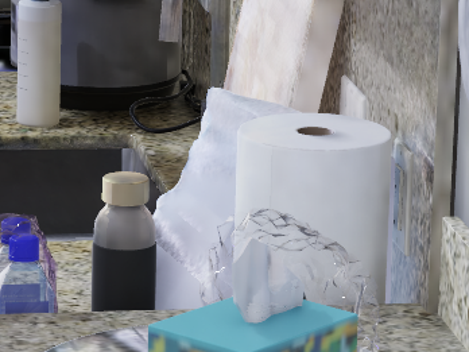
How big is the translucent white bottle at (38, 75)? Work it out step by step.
Real size ≈ 18.1 cm
Edge pixels: (37, 127), (40, 1)
Size in the image = √((40 − 37)² + (127 − 1)²) = 126 px
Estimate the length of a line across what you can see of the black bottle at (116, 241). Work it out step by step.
Real size ≈ 6.6 cm
Edge pixels: (92, 241), (155, 241)
Size in the image = 155 − 92 = 63 px
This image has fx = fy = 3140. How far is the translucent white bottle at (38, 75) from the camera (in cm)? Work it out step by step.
Depth = focal length × real size ÷ size in the image = 3140 × 18.1 ÷ 126 = 451.1 cm
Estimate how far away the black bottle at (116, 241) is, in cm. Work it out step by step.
Depth = focal length × real size ÷ size in the image = 3140 × 6.6 ÷ 63 = 329.0 cm
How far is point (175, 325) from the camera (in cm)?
284.5
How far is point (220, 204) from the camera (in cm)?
342.8
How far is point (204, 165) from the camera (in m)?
3.463
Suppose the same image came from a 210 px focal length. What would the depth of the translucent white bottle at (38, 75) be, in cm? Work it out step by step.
Depth = focal length × real size ÷ size in the image = 210 × 18.1 ÷ 126 = 30.2 cm
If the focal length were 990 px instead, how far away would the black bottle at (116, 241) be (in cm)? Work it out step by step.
Depth = focal length × real size ÷ size in the image = 990 × 6.6 ÷ 63 = 103.7 cm
